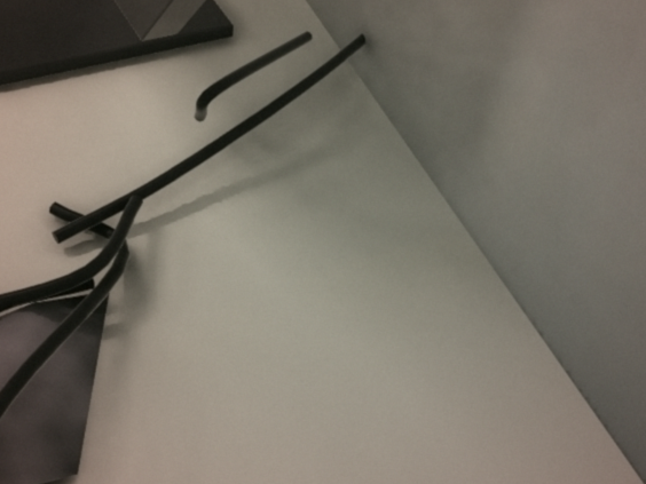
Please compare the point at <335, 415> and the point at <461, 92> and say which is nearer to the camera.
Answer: The point at <335, 415>
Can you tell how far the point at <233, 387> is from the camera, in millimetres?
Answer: About 515 millimetres
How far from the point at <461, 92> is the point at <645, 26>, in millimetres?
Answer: About 154 millimetres
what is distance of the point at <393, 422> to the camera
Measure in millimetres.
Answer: About 510 millimetres
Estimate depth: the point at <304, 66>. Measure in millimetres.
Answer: About 697 millimetres
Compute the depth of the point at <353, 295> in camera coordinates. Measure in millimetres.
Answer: About 564 millimetres
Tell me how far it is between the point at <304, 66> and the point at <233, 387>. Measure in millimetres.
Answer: About 256 millimetres
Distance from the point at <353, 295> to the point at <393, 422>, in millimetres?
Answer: About 79 millimetres
